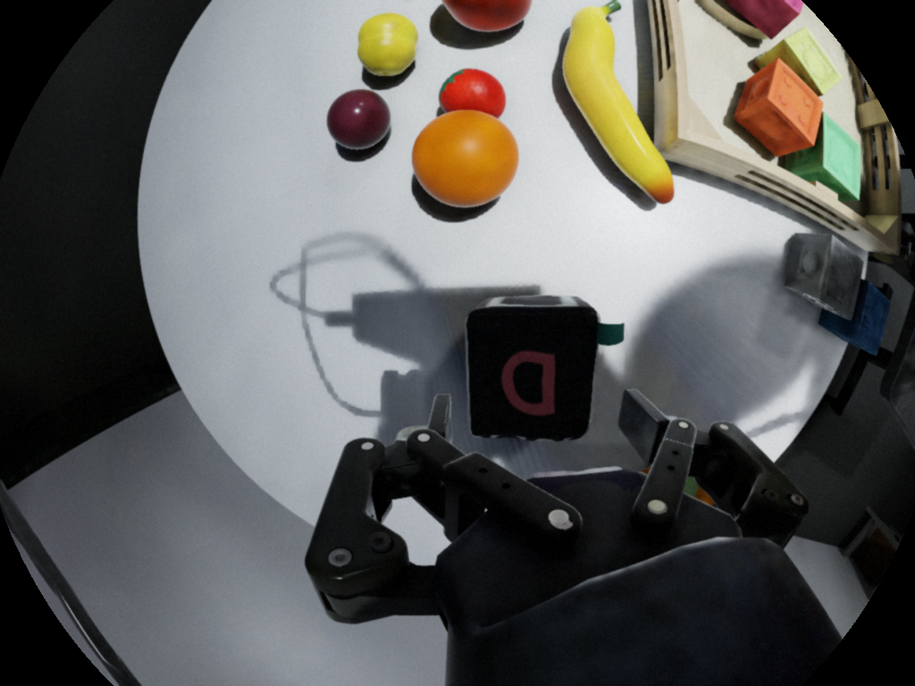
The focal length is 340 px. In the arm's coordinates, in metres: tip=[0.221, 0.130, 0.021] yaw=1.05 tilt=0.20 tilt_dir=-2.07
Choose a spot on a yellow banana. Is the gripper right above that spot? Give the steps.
Yellow banana: at (650, 170)
Spot straight below the gripper: (536, 383)
Offset right in the image ≈ 0.074 m
Offset up in the image ≈ 0.134 m
Image right, in the arm's axes = (cos(yaw), sin(yaw)) = (cos(1.05), sin(1.05)) = (0.498, 0.867)
Image up, in the arm's axes = (-sin(yaw), cos(yaw)) = (-0.867, 0.498)
Move = offset right × image right + offset up × image up = 0.074 × (0.498, 0.867) + 0.134 × (-0.867, 0.498) = (-0.079, 0.131) m
Goal = tip + move = (0.221, 0.130) + (-0.079, 0.131) = (0.142, 0.261) m
Distance to move = √((-0.079)² + 0.131²) = 0.153 m
Lined up (within 0.02 m)? 0.153 ≥ 0.02, so no
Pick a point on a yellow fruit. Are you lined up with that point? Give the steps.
Yellow fruit: at (391, 29)
Spot straight below the gripper: (536, 383)
Offset right in the image ≈ -0.102 m
Offset up in the image ≈ 0.252 m
Image right, in the arm's axes = (cos(yaw), sin(yaw)) = (cos(1.05), sin(1.05)) = (0.498, 0.867)
Image up, in the arm's axes = (-sin(yaw), cos(yaw)) = (-0.867, 0.498)
Move = offset right × image right + offset up × image up = -0.102 × (0.498, 0.867) + 0.252 × (-0.867, 0.498) = (-0.269, 0.037) m
Goal = tip + move = (0.221, 0.130) + (-0.269, 0.037) = (-0.048, 0.167) m
Distance to move = √((-0.269)² + 0.037²) = 0.272 m
Lined up (within 0.02 m)? 0.272 ≥ 0.02, so no
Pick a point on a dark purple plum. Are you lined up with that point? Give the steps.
Dark purple plum: at (356, 112)
Spot straight below the gripper: (536, 383)
Offset right in the image ≈ -0.126 m
Offset up in the image ≈ 0.180 m
Image right, in the arm's axes = (cos(yaw), sin(yaw)) = (cos(1.05), sin(1.05)) = (0.498, 0.867)
Image up, in the arm's axes = (-sin(yaw), cos(yaw)) = (-0.867, 0.498)
Move = offset right × image right + offset up × image up = -0.126 × (0.498, 0.867) + 0.180 × (-0.867, 0.498) = (-0.219, -0.020) m
Goal = tip + move = (0.221, 0.130) + (-0.219, -0.020) = (0.002, 0.110) m
Distance to move = √((-0.219)² + (-0.020)²) = 0.220 m
Lined up (within 0.02 m)? 0.220 ≥ 0.02, so no
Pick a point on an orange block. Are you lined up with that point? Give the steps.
Orange block: at (771, 134)
Spot straight below the gripper: (536, 383)
Offset right in the image ≈ 0.194 m
Offset up in the image ≈ 0.188 m
Image right, in the arm's axes = (cos(yaw), sin(yaw)) = (cos(1.05), sin(1.05)) = (0.498, 0.867)
Image up, in the arm's axes = (-sin(yaw), cos(yaw)) = (-0.867, 0.498)
Move = offset right × image right + offset up × image up = 0.194 × (0.498, 0.867) + 0.188 × (-0.867, 0.498) = (-0.066, 0.262) m
Goal = tip + move = (0.221, 0.130) + (-0.066, 0.262) = (0.155, 0.392) m
Distance to move = √((-0.066)² + 0.262²) = 0.270 m
Lined up (within 0.02 m)? 0.270 ≥ 0.02, so no
